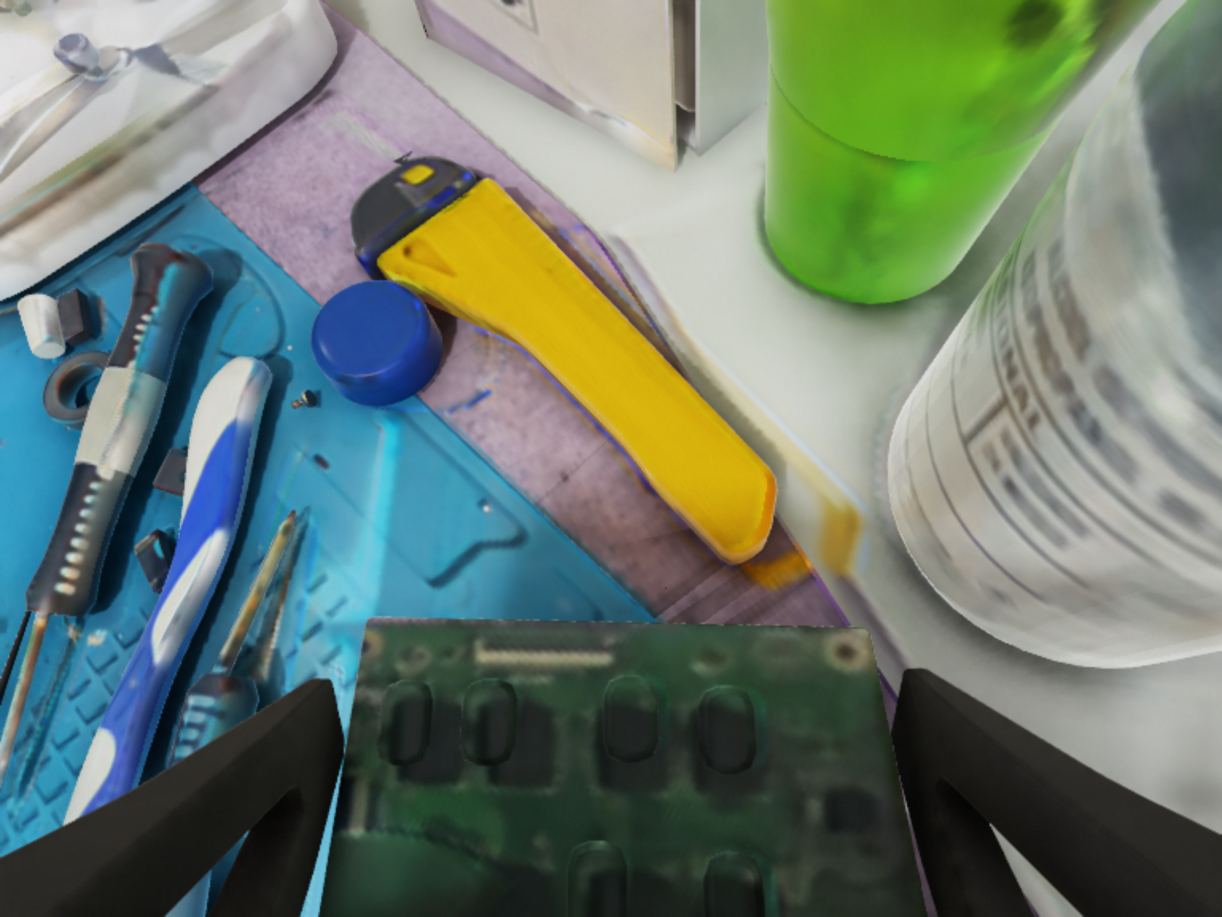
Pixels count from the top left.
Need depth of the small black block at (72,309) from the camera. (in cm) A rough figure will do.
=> 21 cm
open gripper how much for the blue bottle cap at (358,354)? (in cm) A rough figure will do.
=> 3 cm
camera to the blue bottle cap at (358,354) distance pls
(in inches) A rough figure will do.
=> 7 in
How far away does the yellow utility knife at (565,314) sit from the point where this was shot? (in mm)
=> 183 mm
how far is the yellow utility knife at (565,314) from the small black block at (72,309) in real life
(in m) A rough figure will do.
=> 0.14 m
